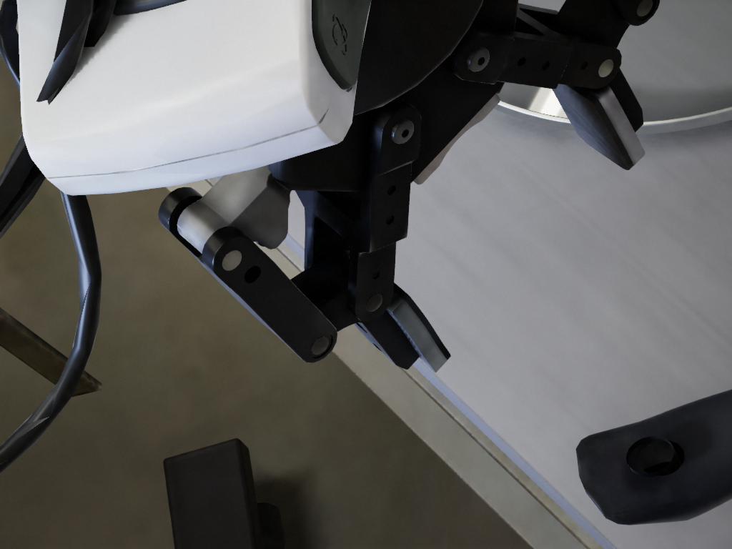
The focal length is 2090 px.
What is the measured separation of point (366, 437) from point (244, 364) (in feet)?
0.452

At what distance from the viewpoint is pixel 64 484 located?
183.6 cm

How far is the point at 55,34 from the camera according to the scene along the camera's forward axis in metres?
0.406

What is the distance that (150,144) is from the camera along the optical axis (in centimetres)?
39.4

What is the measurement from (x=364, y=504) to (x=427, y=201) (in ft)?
3.274

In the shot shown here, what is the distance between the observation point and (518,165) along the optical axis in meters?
0.765

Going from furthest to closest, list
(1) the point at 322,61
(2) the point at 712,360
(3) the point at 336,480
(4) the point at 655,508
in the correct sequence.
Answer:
(3) the point at 336,480 > (2) the point at 712,360 > (4) the point at 655,508 > (1) the point at 322,61

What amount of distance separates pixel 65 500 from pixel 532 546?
47.7cm

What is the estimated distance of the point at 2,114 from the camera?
6.639ft

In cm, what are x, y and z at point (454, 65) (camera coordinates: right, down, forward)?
(2.1, -5.0, 49.9)

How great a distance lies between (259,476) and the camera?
178.3cm

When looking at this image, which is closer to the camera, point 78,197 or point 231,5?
point 231,5

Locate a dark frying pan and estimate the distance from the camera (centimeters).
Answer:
[637,474], 60.5 centimeters

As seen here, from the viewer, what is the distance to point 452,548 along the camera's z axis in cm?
170.4

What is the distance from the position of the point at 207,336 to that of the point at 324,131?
4.834ft

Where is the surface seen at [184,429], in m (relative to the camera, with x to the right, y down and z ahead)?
(-0.158, 0.136, 1.822)

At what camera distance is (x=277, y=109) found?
1.262 ft

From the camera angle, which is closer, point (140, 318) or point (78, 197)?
point (78, 197)
